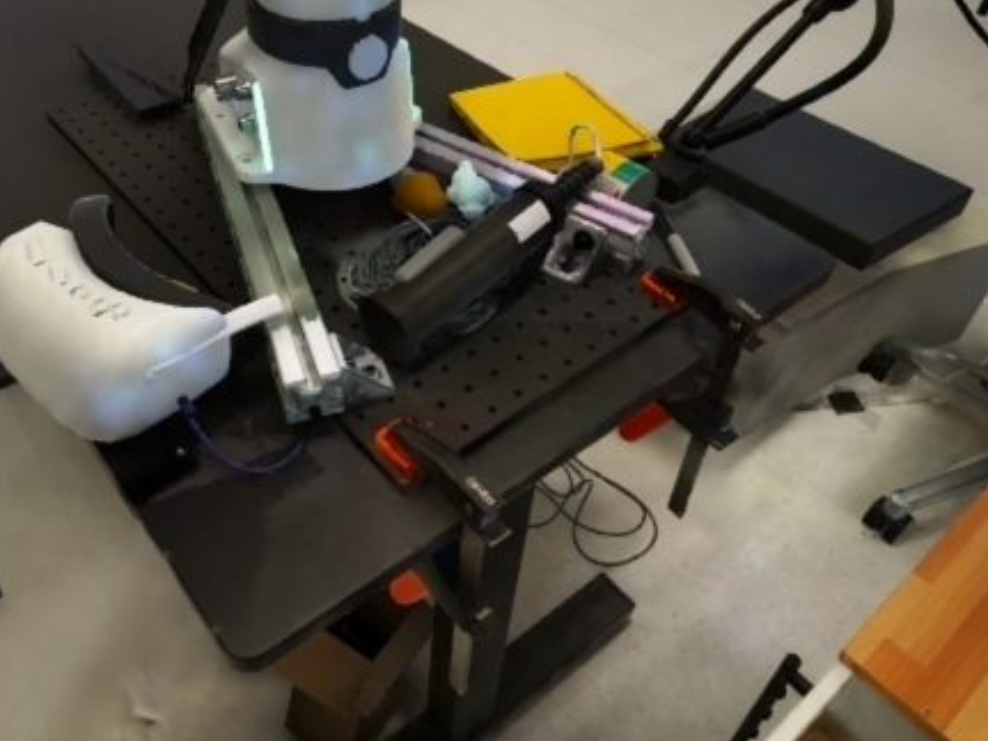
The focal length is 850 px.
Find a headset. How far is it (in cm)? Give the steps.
Pixel: (138, 342)
Endpoints: (96, 440), (187, 284)
Size in pixels = √((187 - 96)² + (440 - 284)²) = 181 px
Physical size ≈ 11.6 cm
Depth = focal length × physical size / size in pixels = 850 × 11.6 / 181 = 54.5 cm
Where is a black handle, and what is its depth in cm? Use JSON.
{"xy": [787, 677], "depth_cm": 77.9}
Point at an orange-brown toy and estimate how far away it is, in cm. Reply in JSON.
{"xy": [432, 200], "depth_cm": 72.9}
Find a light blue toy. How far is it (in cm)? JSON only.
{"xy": [466, 198], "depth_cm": 71.9}
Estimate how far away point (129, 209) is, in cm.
78.1
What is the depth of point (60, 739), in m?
1.116
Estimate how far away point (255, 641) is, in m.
0.475
